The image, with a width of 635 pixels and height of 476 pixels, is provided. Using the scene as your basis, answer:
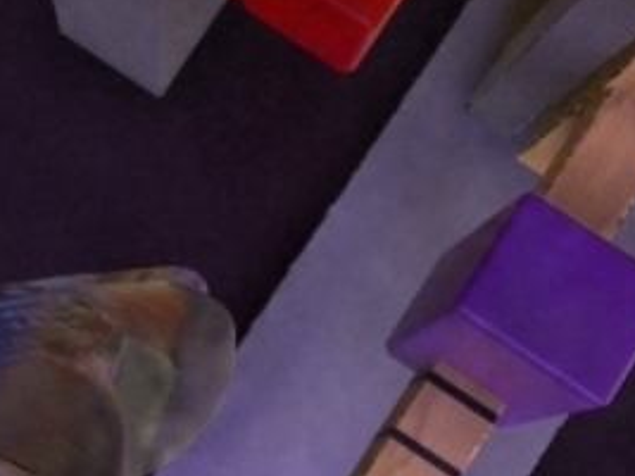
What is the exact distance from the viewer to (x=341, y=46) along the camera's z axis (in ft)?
0.706

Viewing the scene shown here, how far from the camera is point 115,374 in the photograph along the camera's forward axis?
4.67 inches

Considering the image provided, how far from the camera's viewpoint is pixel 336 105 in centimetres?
28.8

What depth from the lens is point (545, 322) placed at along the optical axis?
0.608ft

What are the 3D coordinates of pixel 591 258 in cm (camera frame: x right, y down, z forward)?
(3.5, 0.3, 18.8)

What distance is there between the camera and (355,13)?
0.203 metres

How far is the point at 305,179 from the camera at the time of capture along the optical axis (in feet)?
0.935

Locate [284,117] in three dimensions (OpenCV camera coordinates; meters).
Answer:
(-0.007, -0.024, 0.286)

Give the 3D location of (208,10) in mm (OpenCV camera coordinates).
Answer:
(-21, -43, 271)

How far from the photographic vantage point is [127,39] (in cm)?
25.3

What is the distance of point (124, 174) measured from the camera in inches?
11.06

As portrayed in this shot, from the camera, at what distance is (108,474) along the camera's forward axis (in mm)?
99
